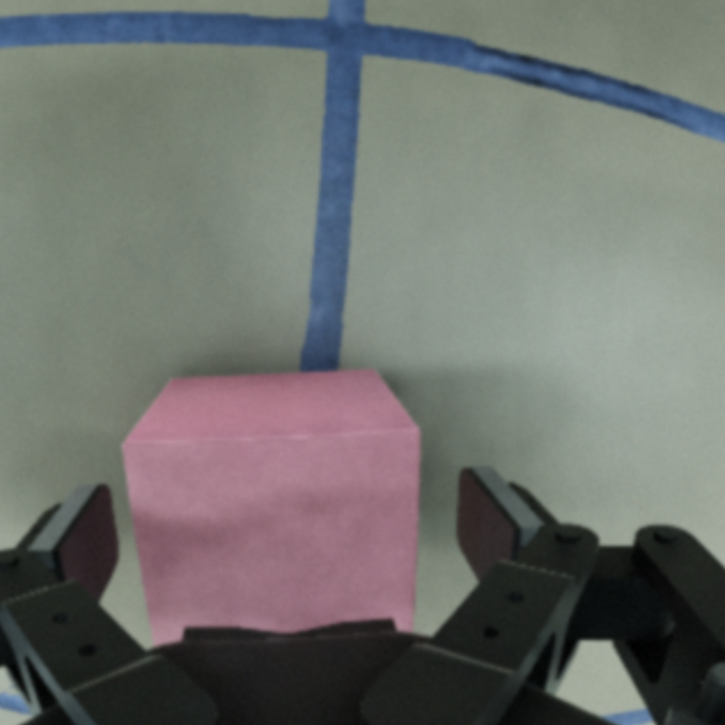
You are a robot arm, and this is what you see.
**Question:** what depth is the surface at column 122, row 329 at
(Unit: meters) Tell me briefly.
**Answer:** 0.162 metres from the camera.

**Question:** How far does the camera sit from the surface at column 333, row 294? (Unit: meters) Answer in a sentence.
**Answer:** I'd say 0.169 metres.

**Question:** If I drew a straight line from the surface at column 297, row 586 to the surface at column 574, row 200, how long would it be? (Unit: meters) Tell me briefly.
**Answer:** Estimated: 0.134 metres.

**Question:** between the surface at column 173, row 519 and the surface at column 53, row 625 which is further from camera
Answer in a sentence.
**Answer:** My answer is the surface at column 173, row 519.

**Question:** Are the camera and the surface at column 333, row 214 less than 0.3 metres apart? True or false?
**Answer:** true

**Question:** Calculate the distance from the surface at column 122, row 329 to the surface at column 333, row 214. (Unit: meters) Answer in a sentence.
**Answer:** They're about 0.068 metres apart.

